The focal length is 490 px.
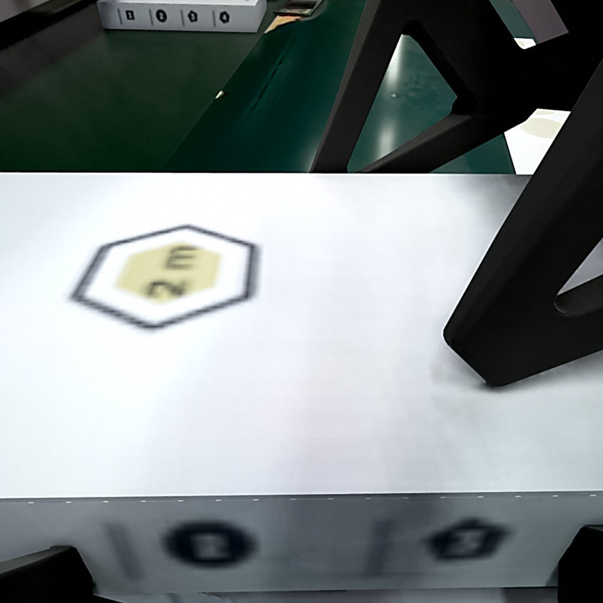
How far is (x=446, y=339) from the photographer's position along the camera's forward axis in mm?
75

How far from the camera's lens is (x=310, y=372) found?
0.08 meters

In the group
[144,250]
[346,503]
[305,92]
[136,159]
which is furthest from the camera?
[305,92]

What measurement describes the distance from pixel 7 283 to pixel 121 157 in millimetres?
293

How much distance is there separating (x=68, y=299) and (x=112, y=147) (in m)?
0.32

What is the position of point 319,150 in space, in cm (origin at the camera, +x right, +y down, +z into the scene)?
(0.5, -4.7, 15.2)

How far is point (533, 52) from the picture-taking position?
0.15 m

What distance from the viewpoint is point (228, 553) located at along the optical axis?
0.07 m

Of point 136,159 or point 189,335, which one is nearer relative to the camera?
point 189,335

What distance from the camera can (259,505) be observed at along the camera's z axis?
0.218ft

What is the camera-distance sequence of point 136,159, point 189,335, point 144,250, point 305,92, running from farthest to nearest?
point 305,92 > point 136,159 > point 144,250 > point 189,335

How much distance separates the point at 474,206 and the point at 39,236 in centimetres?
11.3

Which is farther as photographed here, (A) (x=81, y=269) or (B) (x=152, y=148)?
(B) (x=152, y=148)

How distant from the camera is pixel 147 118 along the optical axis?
41.6cm

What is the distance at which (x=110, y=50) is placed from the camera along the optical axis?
54.5cm

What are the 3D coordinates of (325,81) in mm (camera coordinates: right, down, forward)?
(23, -214, 476)

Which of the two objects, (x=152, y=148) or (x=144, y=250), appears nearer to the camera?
(x=144, y=250)

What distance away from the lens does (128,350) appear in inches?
3.42

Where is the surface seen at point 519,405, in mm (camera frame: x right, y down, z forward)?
(35, 16, 78)

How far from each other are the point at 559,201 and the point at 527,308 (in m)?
0.02

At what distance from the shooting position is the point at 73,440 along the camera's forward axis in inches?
2.81

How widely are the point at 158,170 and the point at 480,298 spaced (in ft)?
1.06
